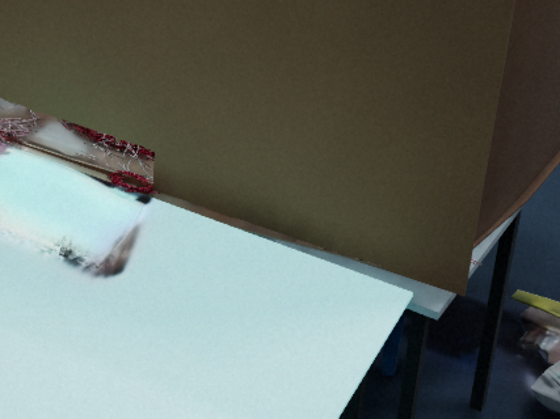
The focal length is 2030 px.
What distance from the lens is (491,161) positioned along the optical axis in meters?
3.28

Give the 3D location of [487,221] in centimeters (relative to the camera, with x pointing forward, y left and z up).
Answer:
(338.4, -34.6, -2.1)

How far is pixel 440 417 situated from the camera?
3886 millimetres

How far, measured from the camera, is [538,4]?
10.402ft

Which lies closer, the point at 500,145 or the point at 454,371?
the point at 500,145

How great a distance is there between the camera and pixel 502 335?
4.09 m

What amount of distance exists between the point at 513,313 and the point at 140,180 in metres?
1.05

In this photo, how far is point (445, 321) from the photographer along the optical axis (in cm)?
411.0

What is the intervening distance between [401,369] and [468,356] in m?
0.14

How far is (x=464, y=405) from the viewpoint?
3918mm

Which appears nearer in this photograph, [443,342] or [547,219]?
[443,342]

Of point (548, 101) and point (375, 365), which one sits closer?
point (548, 101)

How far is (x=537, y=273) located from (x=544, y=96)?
36.77 inches

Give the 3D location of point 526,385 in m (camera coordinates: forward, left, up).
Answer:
(3.975, -0.483, -0.346)

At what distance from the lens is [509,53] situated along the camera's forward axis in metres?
3.15

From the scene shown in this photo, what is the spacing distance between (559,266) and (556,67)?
3.195ft

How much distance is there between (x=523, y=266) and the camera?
4.27 metres
